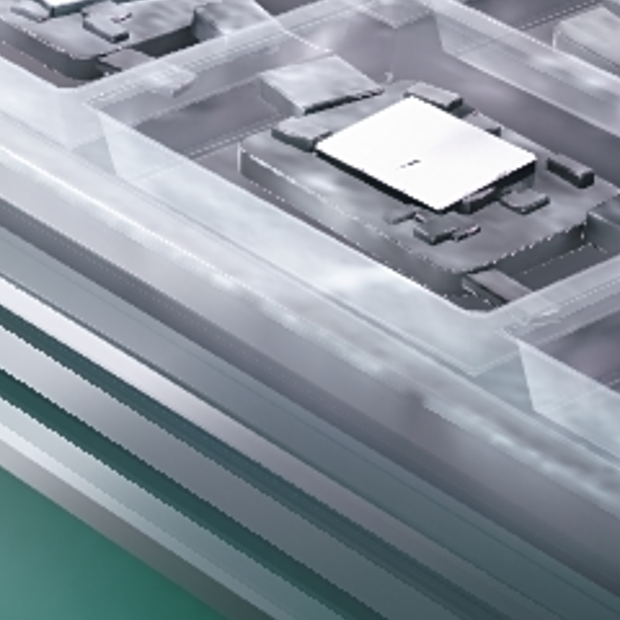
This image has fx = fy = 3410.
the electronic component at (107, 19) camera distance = 416 mm
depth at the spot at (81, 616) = 371 mm
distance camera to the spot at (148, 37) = 416 mm
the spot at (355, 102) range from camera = 402 mm
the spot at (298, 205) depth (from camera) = 386 mm
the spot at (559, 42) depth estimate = 420 mm
